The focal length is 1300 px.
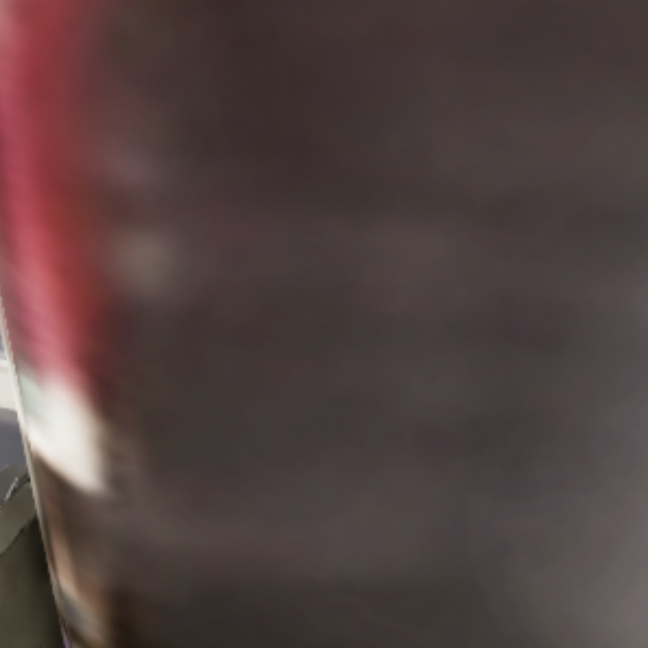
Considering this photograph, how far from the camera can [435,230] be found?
69mm

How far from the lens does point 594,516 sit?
0.080 metres

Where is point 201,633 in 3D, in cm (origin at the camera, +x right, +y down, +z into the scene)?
(-0.8, 2.1, 9.0)

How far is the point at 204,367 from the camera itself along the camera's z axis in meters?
0.076

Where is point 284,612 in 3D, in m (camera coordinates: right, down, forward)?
(-0.003, 0.020, 0.088)

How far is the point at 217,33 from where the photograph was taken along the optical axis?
0.209 feet

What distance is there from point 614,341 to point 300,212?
0.019 metres

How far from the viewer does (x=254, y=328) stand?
0.074 meters

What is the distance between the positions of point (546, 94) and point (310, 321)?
1.9 cm

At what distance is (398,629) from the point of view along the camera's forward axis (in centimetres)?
8.8

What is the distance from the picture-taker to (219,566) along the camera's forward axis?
0.086 metres

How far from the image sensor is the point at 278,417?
0.255 ft
